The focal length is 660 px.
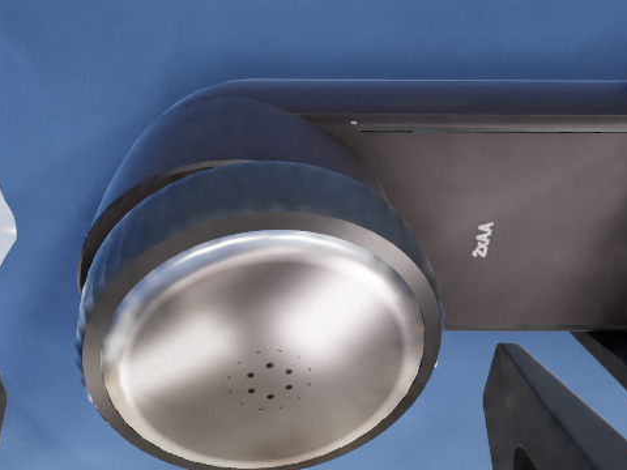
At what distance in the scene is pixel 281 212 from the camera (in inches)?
3.36

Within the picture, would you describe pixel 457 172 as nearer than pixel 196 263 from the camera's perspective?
No

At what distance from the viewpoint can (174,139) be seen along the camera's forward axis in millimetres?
106

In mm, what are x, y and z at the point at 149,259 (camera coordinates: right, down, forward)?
(-22, 3, 86)

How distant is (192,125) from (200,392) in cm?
4.3

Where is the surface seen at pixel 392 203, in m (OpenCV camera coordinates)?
(0.015, -0.006, 0.123)

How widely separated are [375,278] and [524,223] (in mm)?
48

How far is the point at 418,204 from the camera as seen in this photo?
12.4 centimetres

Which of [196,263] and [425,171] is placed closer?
[196,263]

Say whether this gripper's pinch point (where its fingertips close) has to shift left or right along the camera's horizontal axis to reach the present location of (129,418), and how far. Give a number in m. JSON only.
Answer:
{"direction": "left", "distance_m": 0.017}

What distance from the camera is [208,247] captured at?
0.086 meters

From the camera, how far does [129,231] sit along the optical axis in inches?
3.55

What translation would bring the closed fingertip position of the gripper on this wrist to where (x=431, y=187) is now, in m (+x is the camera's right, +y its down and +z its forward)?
(0.033, -0.030, 0.018)

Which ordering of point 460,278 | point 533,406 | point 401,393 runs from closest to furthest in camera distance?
point 533,406 → point 401,393 → point 460,278

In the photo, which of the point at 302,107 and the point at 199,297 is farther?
the point at 302,107

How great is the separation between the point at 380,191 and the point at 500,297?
0.136 ft

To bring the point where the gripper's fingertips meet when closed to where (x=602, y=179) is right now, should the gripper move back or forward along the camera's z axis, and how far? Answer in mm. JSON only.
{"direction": "forward", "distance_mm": 18}

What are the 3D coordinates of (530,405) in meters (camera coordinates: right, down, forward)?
(0.028, 0.022, 0.087)

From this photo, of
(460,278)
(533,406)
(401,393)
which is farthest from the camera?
(460,278)

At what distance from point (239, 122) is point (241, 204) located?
1.01 inches

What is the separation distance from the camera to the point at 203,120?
108 millimetres

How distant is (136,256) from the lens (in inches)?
3.39

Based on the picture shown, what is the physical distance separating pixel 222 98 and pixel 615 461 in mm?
81

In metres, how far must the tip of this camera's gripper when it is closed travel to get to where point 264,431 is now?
0.011

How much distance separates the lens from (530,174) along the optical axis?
0.120m

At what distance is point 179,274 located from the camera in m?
0.086
